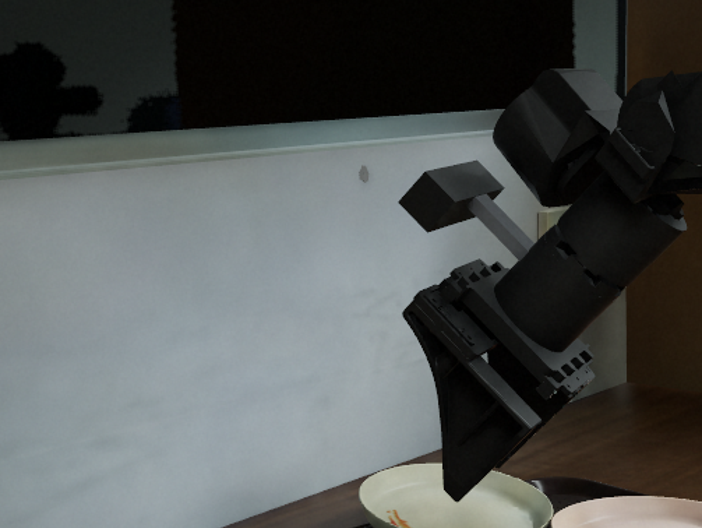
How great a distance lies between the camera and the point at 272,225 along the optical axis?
1.416 meters

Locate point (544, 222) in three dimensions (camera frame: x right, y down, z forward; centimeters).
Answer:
(24.2, -5.1, 178.3)

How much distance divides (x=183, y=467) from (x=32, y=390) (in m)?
0.199

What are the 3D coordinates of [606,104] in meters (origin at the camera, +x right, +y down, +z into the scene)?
(0.147, -0.091, 0.824)

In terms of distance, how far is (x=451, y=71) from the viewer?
1.692 meters

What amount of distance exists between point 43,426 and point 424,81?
661 mm

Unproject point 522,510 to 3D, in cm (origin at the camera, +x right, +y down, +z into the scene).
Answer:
(16.8, 24.0, 138.0)

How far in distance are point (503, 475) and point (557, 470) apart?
0.168m

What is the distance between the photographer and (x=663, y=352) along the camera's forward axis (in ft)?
6.423

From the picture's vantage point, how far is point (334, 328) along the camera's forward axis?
150.0cm

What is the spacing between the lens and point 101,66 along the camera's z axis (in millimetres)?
1285

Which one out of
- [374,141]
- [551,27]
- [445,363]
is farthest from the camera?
[551,27]

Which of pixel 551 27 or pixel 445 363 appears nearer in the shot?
pixel 445 363

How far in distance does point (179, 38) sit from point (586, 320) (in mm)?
653

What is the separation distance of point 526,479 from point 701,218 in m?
0.540

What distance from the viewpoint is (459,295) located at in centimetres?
82.5

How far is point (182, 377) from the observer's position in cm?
133.3

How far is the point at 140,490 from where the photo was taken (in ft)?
4.270

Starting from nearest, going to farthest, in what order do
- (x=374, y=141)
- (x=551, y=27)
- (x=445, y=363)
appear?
(x=445, y=363), (x=374, y=141), (x=551, y=27)

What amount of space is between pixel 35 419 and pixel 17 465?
0.042 metres

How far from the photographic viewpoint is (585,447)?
5.435 ft
